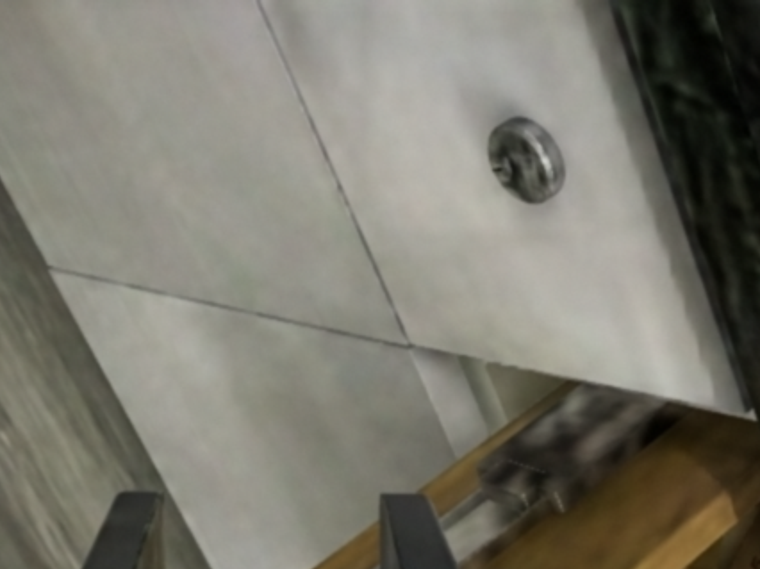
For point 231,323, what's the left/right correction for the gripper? 0.023 meters left.
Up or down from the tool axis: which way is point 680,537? Down.
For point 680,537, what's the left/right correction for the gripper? 0.117 meters right.
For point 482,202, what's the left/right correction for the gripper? 0.064 meters right.
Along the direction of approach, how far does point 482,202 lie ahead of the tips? 0.187 meters.
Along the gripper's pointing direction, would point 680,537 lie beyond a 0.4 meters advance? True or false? False.
